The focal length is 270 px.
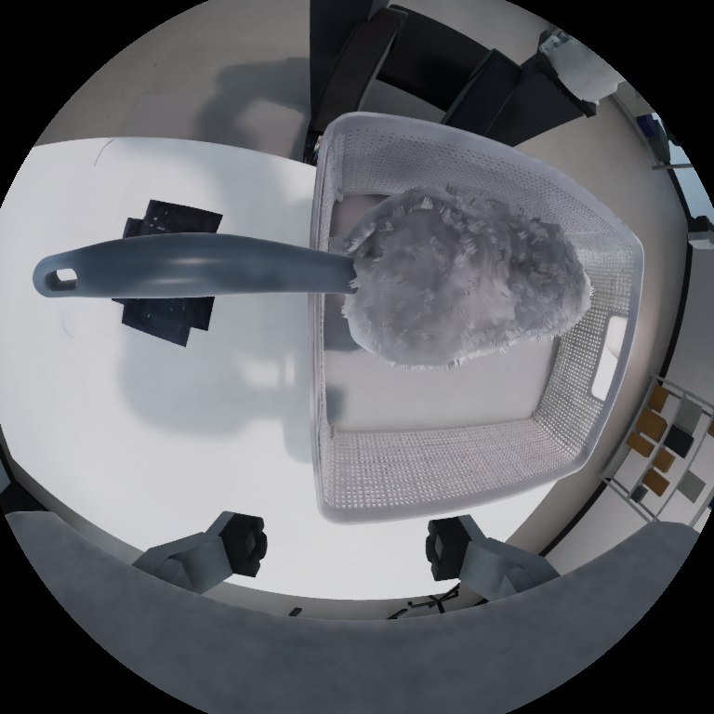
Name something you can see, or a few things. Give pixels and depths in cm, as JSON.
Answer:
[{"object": "grey duster", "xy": [397, 277], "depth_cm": 10.0}]

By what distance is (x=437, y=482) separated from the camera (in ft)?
0.765

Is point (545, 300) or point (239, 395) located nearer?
point (545, 300)

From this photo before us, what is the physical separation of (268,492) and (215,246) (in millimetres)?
336

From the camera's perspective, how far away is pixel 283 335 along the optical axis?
0.259 metres

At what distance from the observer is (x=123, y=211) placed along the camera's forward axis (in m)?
0.185

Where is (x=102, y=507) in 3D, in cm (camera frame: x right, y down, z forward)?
(-52.4, 30.9, 30.3)

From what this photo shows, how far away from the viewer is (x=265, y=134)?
74.3cm

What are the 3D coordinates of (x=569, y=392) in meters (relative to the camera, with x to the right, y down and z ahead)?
(0.289, 0.049, 0.279)

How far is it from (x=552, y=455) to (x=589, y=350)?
14.3 centimetres

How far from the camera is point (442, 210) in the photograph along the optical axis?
98 millimetres

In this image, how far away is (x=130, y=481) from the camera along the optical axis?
0.290 metres

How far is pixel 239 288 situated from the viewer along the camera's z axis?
0.095 meters

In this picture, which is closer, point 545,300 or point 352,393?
point 545,300

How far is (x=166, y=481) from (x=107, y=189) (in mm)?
406

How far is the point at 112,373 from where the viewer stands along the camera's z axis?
23.9 centimetres

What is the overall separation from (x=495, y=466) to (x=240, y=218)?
14.70 inches

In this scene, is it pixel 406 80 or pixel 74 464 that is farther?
pixel 406 80
